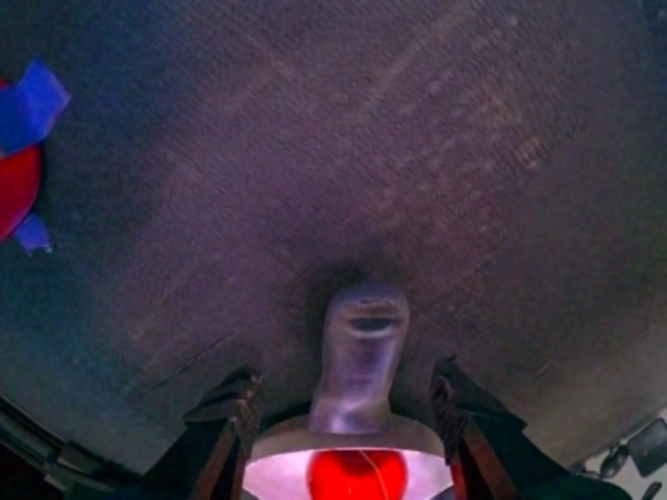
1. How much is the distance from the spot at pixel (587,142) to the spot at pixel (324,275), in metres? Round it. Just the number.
0.10
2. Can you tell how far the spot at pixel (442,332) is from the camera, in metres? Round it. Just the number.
0.13
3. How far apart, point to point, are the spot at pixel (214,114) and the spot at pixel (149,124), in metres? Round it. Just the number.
0.02
